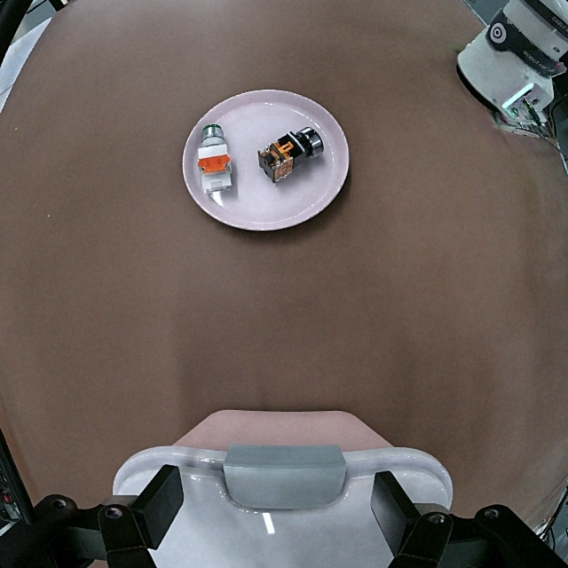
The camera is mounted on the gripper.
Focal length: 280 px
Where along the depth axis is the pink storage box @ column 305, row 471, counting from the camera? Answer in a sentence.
Seen from the camera, the pink storage box @ column 305, row 471 lies at a depth of 12.0 centimeters.
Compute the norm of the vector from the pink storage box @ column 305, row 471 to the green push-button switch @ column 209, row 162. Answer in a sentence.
From the pink storage box @ column 305, row 471 to the green push-button switch @ column 209, row 162 it is 27.9 centimeters.
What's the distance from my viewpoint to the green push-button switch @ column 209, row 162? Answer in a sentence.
Relative to the camera, the green push-button switch @ column 209, row 162 sits at a depth of 26.1 centimeters.
